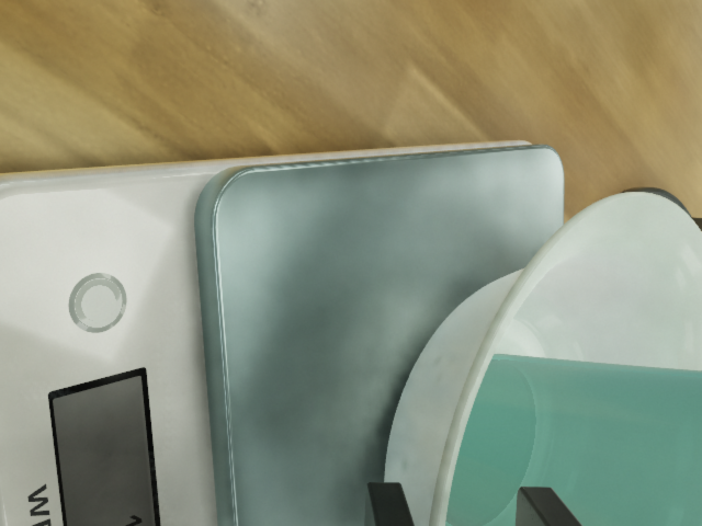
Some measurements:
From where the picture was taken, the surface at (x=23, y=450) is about 15.1 cm away.
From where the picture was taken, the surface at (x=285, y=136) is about 21.0 cm away.
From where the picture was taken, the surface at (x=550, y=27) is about 29.3 cm away.
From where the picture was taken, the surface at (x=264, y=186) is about 17.6 cm away.
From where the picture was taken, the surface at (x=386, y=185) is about 20.3 cm away.
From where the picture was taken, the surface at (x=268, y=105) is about 20.5 cm away.
